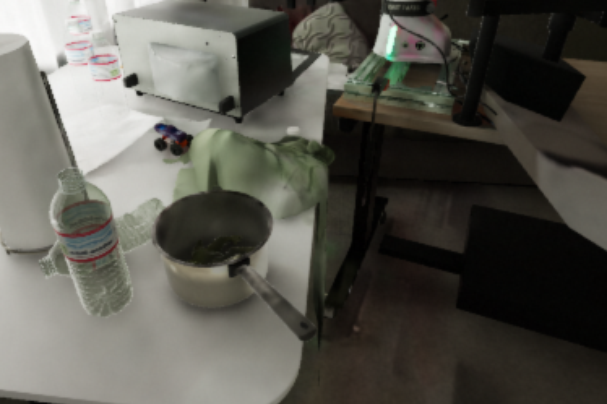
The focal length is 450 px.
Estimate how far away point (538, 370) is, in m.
1.30
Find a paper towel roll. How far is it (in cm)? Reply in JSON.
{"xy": [4, 75], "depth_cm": 51.4}
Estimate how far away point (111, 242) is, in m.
0.51
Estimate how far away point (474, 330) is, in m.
1.42
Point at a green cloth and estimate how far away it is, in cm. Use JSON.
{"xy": [253, 164], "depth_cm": 75.8}
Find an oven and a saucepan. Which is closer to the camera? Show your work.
Oven: pixel (232, 55), depth ≈ 90.1 cm
Saucepan: pixel (250, 223), depth ≈ 63.7 cm
Compare the depths: 63.7 < 90.1
Closer: saucepan
